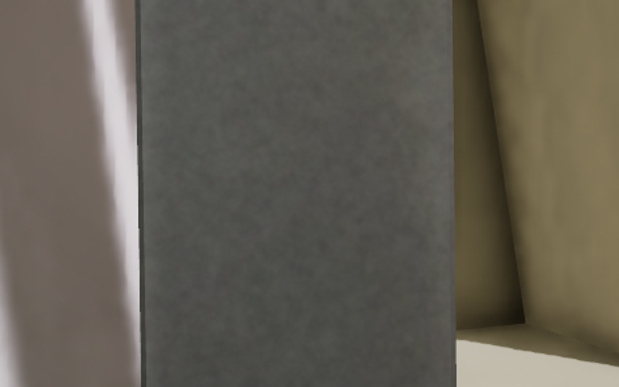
Using depth, how far is the point at (467,96) from the point at (169,184) in inches? 9.5 inches
Looking at this photo, what's the depth of the point at (607,157) in inches? 10.5 inches
How far is it from the point at (588,257) over to the point at (290,307) in inches? 7.8 inches
I want to know how far the point at (467,96) is from the camera. I need it in inches. 13.0 inches
